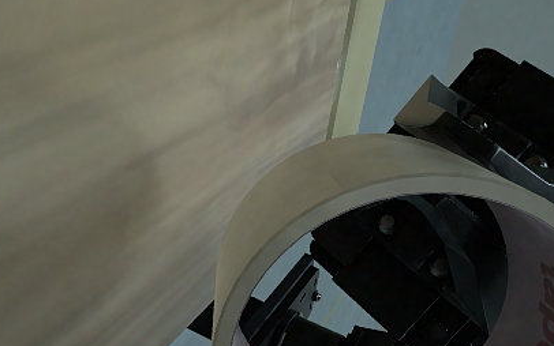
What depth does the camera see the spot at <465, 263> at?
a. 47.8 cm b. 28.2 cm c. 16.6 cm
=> c
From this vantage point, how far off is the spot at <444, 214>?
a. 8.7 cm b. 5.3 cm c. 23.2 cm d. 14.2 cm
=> d
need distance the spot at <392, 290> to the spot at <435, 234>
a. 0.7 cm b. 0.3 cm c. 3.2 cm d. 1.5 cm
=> c
